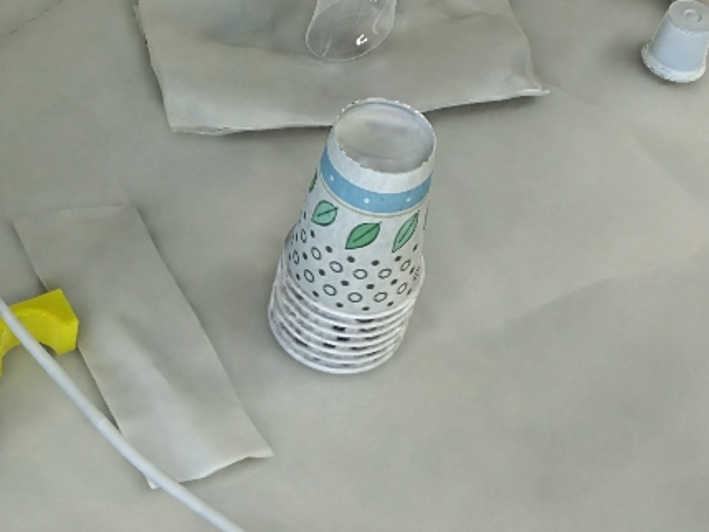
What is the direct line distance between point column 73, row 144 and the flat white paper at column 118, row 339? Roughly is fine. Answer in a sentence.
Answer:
It comes to 17 cm.
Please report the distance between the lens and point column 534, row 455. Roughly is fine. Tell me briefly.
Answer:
Somewhere near 97 cm.
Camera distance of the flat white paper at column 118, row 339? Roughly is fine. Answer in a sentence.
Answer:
It's about 96 cm away.
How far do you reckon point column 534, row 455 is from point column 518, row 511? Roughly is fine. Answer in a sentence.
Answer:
It comes to 4 cm.
